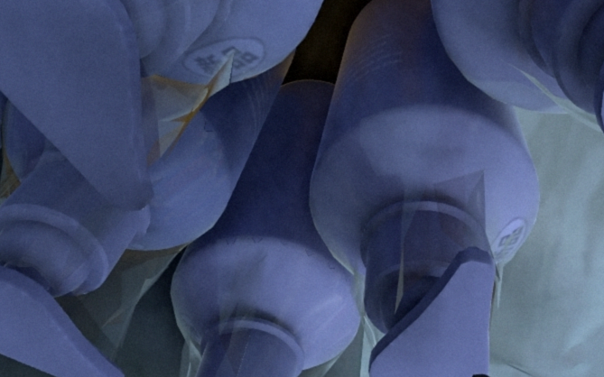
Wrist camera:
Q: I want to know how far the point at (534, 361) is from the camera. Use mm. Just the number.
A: 1374
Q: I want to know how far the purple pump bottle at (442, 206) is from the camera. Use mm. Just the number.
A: 140
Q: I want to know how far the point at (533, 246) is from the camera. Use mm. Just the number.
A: 1156
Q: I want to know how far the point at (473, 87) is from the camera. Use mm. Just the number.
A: 181
